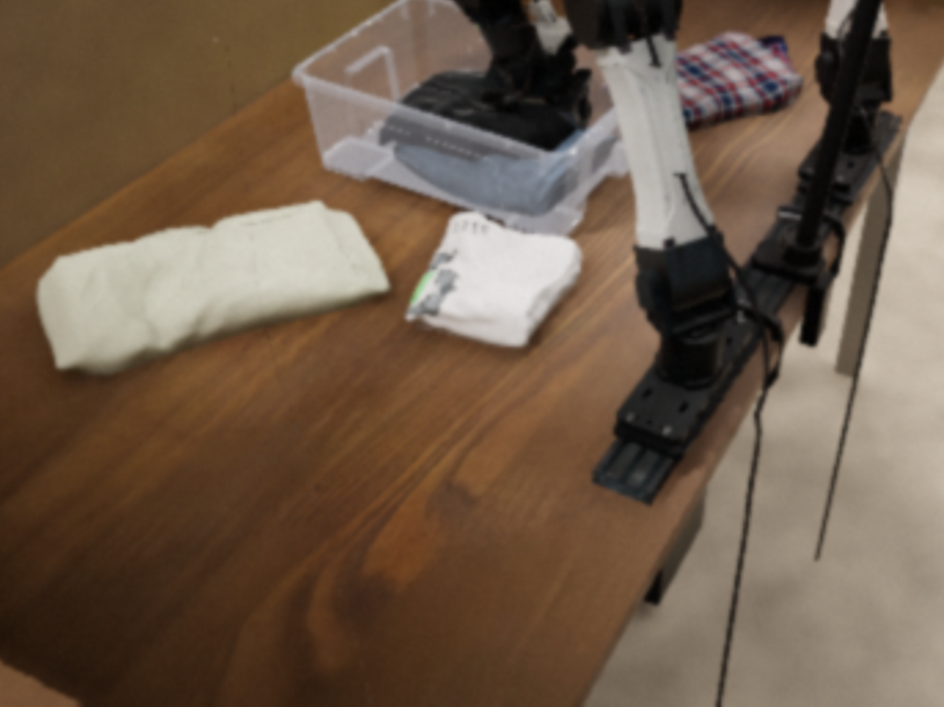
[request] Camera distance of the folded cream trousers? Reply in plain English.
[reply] Roughly 4.6 feet.
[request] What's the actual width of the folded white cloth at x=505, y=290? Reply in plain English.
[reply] It's about 0.5 feet across.
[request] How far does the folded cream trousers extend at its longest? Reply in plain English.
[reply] 1.1 feet end to end.
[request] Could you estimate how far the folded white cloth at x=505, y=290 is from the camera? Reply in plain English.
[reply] The depth is 4.5 feet.
